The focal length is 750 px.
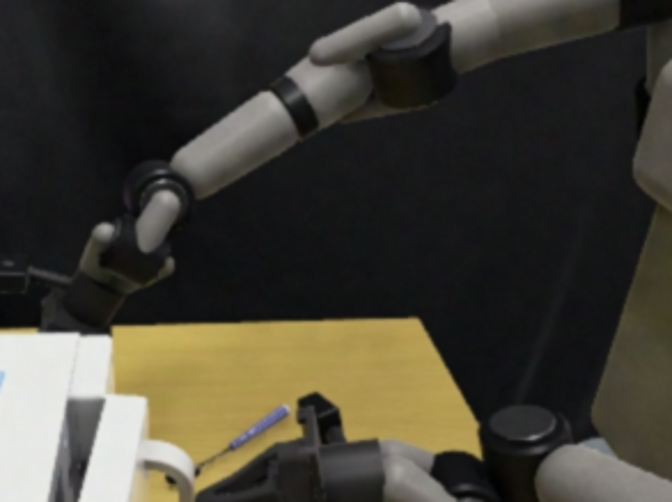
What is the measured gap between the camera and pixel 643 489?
48.1 centimetres

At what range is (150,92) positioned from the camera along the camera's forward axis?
4.455 ft

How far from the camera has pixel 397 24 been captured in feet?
2.335

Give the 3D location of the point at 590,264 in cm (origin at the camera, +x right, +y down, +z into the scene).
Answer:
(55.2, 3.0, 174.3)

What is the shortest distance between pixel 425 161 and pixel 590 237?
430 millimetres

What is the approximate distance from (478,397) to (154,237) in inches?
53.24

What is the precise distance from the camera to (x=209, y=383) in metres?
0.971

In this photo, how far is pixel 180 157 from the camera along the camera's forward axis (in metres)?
0.721

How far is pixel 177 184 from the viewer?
705 mm

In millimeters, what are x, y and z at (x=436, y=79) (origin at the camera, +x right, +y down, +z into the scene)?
(93, -163, 732)

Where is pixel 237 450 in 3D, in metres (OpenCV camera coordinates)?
(-0.116, 0.231, 0.867)

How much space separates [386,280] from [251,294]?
295mm

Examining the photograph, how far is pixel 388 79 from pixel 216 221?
0.860 metres

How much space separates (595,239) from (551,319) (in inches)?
8.50

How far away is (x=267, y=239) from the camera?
157.0 centimetres

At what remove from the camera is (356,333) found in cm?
111.3

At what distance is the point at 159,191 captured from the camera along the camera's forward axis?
700 mm
